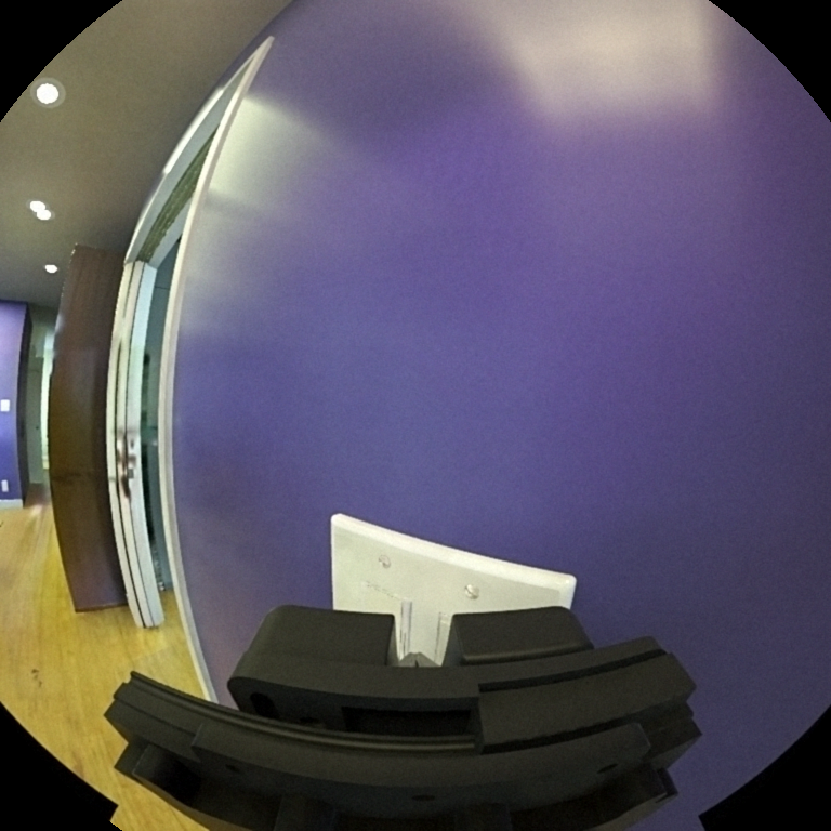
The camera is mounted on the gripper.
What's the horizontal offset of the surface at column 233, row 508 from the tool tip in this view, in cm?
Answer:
My estimate is 15.7 centimeters left.
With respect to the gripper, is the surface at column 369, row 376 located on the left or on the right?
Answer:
Left!
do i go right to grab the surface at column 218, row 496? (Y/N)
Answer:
N
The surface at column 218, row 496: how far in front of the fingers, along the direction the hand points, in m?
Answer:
That'd be 0.159 meters.
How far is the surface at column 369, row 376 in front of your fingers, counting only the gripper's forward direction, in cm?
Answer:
Roughly 6.2 centimeters.
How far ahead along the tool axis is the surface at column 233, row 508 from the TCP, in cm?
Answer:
It's 13.8 centimeters.
